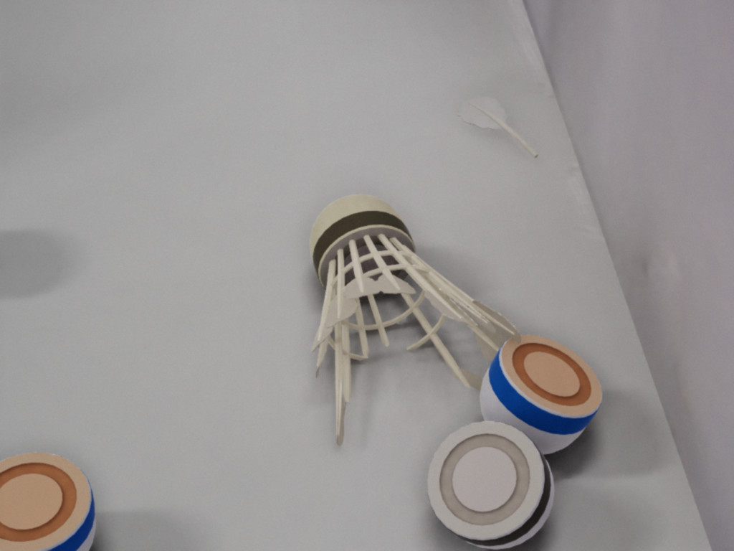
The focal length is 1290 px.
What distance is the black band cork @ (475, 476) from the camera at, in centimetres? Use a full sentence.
From where the picture was taken, the black band cork @ (475, 476) is about 28.1 cm away.
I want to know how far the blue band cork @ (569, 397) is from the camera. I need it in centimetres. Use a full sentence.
The camera sees the blue band cork @ (569, 397) at a depth of 29.7 cm.
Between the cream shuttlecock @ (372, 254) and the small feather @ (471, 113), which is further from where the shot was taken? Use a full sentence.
Between the cream shuttlecock @ (372, 254) and the small feather @ (471, 113), the one that lies farther from the camera is the small feather.
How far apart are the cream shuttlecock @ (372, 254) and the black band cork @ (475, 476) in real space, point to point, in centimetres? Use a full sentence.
The Euclidean distance from the cream shuttlecock @ (372, 254) to the black band cork @ (475, 476) measures 6.7 cm.
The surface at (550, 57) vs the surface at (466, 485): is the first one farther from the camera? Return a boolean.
True
